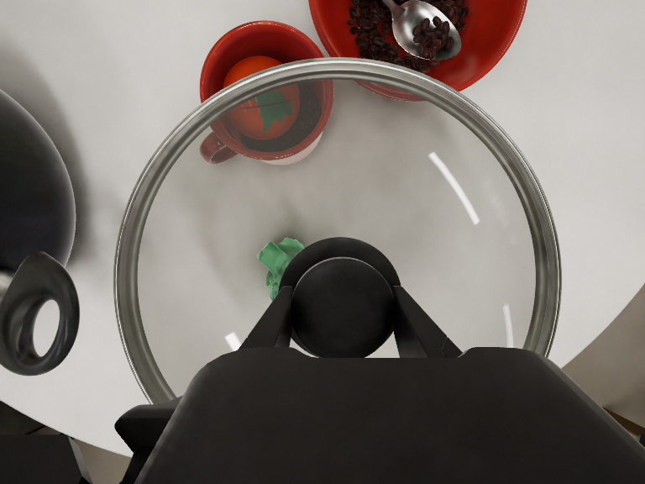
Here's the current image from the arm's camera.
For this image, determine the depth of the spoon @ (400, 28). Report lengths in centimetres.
~28.3 cm.

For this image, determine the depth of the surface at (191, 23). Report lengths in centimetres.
~29.6 cm.

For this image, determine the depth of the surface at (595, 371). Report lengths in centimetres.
~114.0 cm.

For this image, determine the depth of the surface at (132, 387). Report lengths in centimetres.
~33.4 cm.

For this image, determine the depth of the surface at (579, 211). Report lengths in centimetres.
~31.9 cm.

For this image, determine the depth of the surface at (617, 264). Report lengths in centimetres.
~32.5 cm.

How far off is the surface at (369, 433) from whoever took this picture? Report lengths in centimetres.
~2.7 cm.

